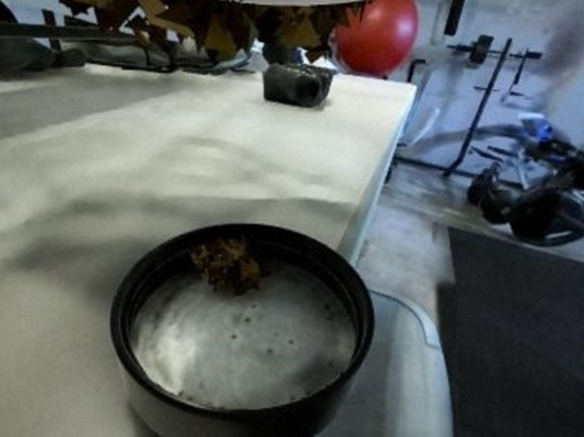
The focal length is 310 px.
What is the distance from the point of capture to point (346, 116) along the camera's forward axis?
12.00 inches

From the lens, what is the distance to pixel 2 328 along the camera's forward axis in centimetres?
6.2

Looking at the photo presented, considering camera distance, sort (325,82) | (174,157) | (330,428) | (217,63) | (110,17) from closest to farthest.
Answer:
(110,17) → (174,157) → (330,428) → (325,82) → (217,63)

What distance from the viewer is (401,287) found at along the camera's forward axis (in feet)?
4.733

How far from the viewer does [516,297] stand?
148.1cm

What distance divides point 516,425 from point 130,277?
128.4 cm

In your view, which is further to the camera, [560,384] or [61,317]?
[560,384]

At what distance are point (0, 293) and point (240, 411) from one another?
0.067 meters

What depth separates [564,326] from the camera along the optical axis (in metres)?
1.352

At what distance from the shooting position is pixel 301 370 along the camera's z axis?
0.058 metres

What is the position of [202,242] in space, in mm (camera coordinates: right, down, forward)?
(-23, 6, 78)

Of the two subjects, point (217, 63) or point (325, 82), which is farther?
point (217, 63)

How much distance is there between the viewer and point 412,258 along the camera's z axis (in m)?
1.665

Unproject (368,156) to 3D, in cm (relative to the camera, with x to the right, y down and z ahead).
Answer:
(4.8, -4.0, 19.7)

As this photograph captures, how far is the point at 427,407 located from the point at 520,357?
3.760 feet

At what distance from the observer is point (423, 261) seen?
1.652 meters

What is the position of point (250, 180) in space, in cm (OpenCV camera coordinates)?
(-1.9, -1.8, 14.2)

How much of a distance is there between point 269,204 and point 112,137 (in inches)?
4.36

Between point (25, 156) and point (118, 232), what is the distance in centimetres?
8.4

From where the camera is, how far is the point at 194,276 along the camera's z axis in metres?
0.077

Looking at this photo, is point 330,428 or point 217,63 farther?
point 217,63

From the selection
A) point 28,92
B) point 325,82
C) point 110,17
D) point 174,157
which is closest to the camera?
point 110,17

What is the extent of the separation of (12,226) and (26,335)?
0.048 m
